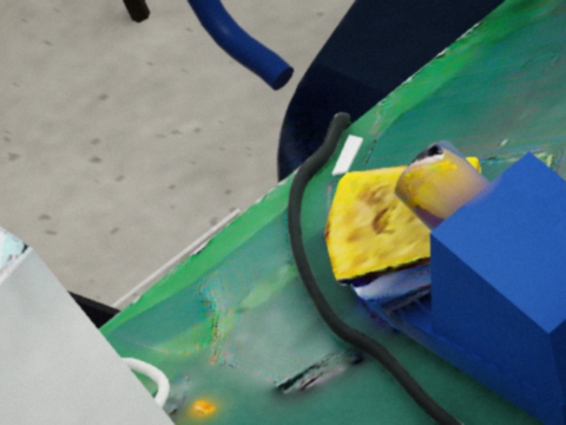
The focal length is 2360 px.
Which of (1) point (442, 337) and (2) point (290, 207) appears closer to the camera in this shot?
(1) point (442, 337)

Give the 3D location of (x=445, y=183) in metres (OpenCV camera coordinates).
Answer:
(0.063, -0.011, 0.924)

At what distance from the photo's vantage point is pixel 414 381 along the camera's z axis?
942 millimetres

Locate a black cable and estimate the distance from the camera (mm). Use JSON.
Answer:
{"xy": [389, 359], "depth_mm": 955}

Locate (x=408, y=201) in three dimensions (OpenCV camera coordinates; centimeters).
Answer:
(5.0, -0.4, 93.3)

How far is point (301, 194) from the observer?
105.3cm

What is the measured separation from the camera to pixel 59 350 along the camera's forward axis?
2.314 ft

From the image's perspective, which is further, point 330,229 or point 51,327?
point 330,229

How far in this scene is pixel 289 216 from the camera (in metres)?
1.038

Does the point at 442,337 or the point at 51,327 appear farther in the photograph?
the point at 442,337

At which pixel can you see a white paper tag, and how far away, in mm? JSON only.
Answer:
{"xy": [341, 167], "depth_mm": 1064}

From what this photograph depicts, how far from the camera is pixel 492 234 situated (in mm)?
899

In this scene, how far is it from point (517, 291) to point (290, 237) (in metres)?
0.167

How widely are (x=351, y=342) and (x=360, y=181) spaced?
81mm

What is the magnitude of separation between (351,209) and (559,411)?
15.2cm

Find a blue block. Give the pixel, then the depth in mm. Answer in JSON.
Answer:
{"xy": [522, 267], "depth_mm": 891}

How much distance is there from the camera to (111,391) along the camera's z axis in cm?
72.6

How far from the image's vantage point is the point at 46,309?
0.696m

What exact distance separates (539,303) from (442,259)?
44 millimetres

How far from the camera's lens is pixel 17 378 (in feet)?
2.291
